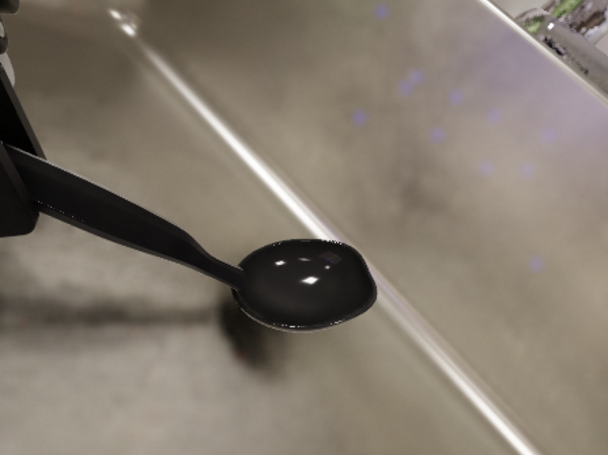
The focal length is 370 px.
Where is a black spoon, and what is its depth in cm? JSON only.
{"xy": [318, 291], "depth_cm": 18.9}
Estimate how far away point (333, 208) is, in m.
0.262
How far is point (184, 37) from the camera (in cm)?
28.9
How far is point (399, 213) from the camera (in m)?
0.240
